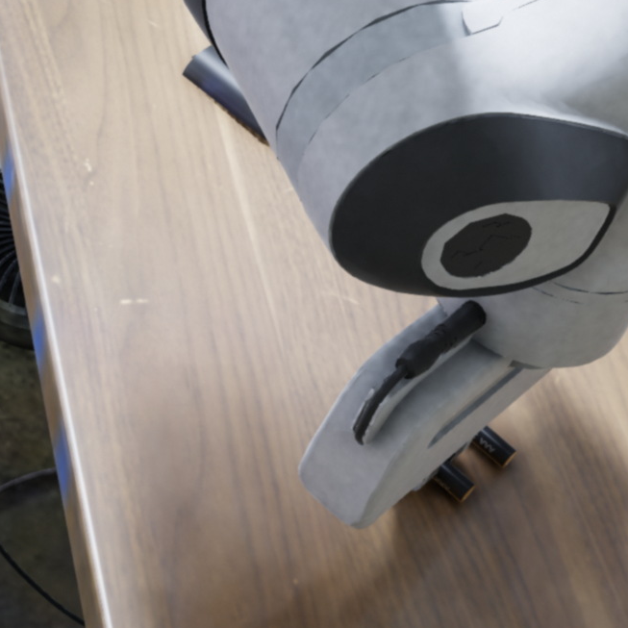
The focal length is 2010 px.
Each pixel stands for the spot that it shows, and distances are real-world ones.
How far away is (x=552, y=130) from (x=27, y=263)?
0.338 metres

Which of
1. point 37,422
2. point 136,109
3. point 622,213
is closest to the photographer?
point 622,213

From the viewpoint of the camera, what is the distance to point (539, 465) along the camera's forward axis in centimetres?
92.3

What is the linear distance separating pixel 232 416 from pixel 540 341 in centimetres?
17.2

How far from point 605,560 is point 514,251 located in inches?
10.26

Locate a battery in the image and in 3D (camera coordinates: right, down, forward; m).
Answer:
(450, 478), at (0.060, 0.073, 0.889)

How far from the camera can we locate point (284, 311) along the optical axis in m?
0.939

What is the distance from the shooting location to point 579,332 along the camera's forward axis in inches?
30.27

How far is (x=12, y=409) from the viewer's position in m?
1.969

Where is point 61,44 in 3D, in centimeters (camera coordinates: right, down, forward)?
(-12.7, -13.6, 101.3)

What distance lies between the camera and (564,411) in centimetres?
95.1

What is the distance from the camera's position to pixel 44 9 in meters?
1.027

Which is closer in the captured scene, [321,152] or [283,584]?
[321,152]

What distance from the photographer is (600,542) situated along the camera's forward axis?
2.965 feet

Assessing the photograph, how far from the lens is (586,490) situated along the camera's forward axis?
0.922 meters

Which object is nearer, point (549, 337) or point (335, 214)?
point (335, 214)

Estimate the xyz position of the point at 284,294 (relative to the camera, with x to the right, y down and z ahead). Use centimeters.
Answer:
(-1.4, -0.9, 94.5)

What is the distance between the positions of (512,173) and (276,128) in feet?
0.290
